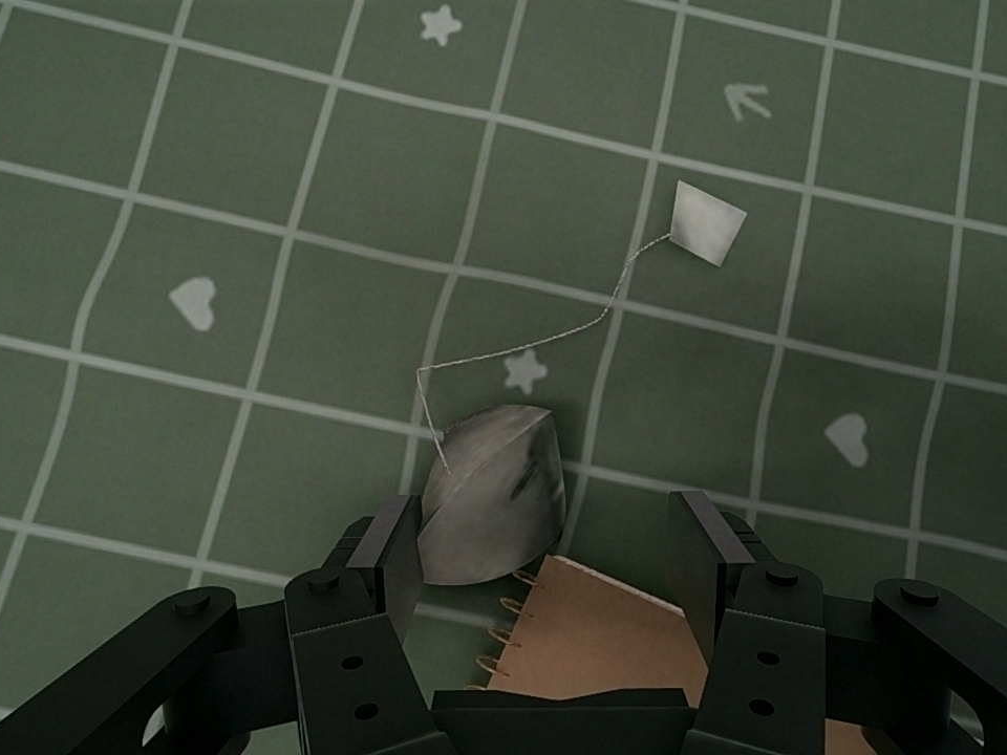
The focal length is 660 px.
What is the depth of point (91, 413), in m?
0.178
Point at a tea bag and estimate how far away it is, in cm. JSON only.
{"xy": [500, 484], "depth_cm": 15.3}
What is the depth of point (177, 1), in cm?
19.3
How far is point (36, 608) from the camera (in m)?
0.171
